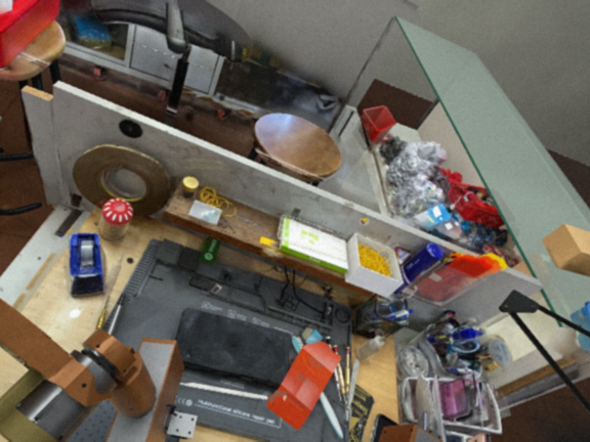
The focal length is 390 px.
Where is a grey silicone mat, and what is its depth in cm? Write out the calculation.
Position in the image: (167, 261)
Opposite edges: (123, 288), (351, 342)
Span in pixels = √((351 − 123)² + (342 − 288)²) = 234 px
Physical span ≈ 45.7 cm
Depth = focal length × physical span ÷ span in pixels = 390 × 45.7 ÷ 234 = 76.2 cm
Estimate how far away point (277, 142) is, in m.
1.34
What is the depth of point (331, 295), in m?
0.89
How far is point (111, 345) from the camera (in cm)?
33.9
